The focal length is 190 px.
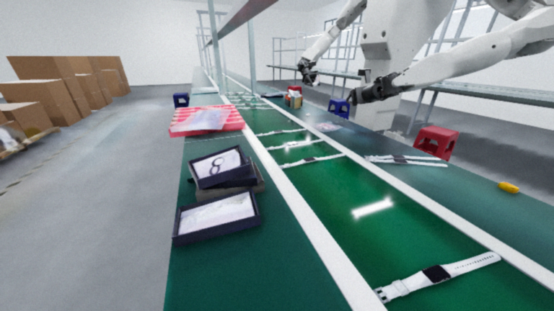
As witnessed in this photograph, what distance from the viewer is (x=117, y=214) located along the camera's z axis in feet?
5.047

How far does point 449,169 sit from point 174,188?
1998 mm

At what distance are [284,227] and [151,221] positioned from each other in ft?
4.877

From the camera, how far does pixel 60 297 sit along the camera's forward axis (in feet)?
3.301

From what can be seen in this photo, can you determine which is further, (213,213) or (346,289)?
(213,213)

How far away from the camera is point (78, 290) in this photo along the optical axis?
1.037 m

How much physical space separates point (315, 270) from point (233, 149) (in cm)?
38.7

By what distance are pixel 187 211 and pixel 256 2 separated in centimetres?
73.0

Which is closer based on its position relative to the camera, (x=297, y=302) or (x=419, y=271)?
(x=297, y=302)

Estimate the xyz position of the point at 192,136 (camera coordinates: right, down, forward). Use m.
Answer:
(-0.404, -0.091, 0.903)

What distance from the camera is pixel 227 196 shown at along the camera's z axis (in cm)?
48.1

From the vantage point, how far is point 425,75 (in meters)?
0.598

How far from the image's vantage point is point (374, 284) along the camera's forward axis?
0.319 metres

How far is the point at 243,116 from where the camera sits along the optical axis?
1198mm

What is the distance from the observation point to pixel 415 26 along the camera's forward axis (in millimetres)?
921

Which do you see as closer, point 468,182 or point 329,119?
point 468,182

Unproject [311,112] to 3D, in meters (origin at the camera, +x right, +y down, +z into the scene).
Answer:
(0.233, -0.292, 1.291)

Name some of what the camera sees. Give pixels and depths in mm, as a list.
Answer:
- green conveyor belt (391, 243): 389 mm
- open box (206, 213): 431 mm
- translucent bag (198, 117): 980 mm
